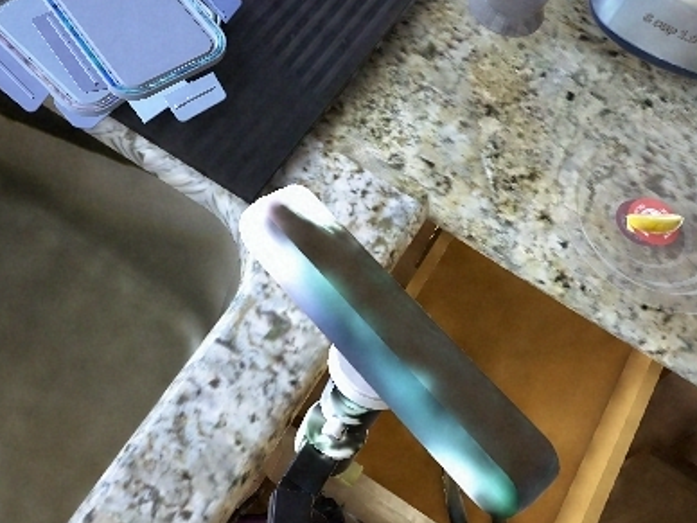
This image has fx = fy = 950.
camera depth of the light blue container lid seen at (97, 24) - 0.911 m
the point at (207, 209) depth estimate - 0.902 m
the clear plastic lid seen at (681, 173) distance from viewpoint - 0.981 m
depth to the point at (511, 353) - 1.056 m
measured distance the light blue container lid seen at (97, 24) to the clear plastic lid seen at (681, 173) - 0.608 m
